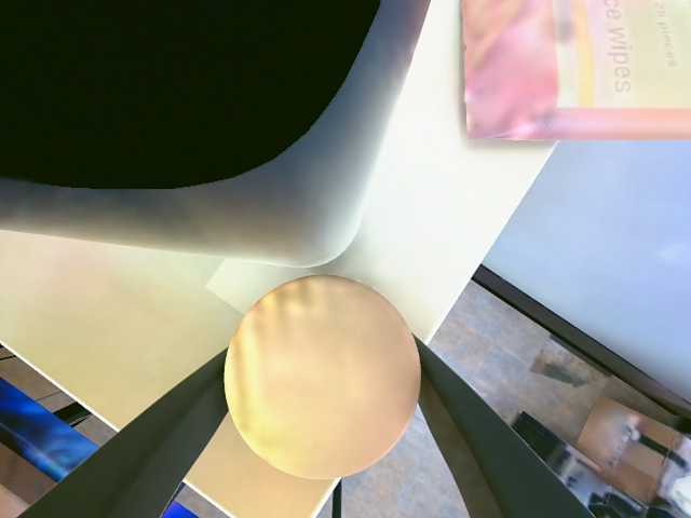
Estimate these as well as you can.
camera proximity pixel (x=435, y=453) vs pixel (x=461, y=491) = Pixel (x=461, y=491).
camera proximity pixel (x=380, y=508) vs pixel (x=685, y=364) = Pixel (x=685, y=364).
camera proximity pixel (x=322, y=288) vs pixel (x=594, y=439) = Pixel (x=322, y=288).
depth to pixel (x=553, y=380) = 0.98 meters.
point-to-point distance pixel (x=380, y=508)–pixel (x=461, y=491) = 1.34 meters.
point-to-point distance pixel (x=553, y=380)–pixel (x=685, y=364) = 0.44 meters.
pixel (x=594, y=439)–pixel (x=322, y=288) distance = 1.53 meters.
